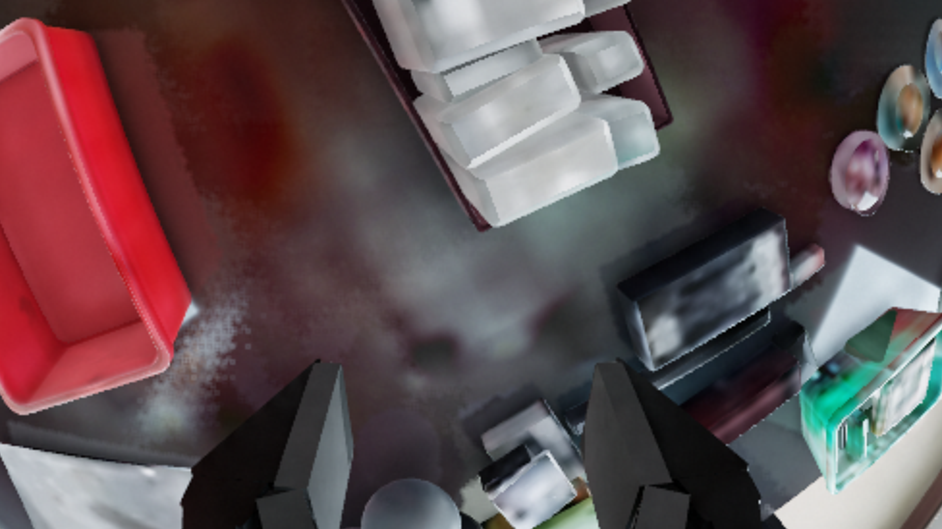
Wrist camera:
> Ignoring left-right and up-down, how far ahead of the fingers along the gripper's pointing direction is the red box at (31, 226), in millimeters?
Roughly 99 millimeters ahead of the tips.
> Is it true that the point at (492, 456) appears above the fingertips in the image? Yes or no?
No.
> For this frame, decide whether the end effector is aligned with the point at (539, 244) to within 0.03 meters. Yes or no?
No
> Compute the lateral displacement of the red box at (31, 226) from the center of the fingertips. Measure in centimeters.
Should be 20.5 centimeters left.
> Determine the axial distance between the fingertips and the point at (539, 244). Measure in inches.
5.7 inches more.
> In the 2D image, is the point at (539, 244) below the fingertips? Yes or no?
No.
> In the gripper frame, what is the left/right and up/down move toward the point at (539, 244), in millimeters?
Move 40 millimeters right and 23 millimeters down.
